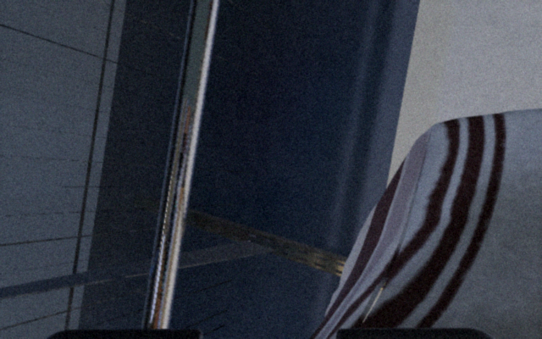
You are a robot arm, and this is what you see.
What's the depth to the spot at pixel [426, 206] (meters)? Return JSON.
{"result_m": 0.13}
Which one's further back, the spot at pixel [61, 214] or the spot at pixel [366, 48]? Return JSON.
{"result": "spot at pixel [61, 214]"}
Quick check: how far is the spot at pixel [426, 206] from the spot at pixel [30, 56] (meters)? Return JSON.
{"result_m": 0.82}
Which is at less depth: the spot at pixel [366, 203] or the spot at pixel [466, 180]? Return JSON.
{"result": "spot at pixel [466, 180]"}
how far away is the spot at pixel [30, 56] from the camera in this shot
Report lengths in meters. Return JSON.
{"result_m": 0.72}
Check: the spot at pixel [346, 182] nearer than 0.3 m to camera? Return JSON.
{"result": false}
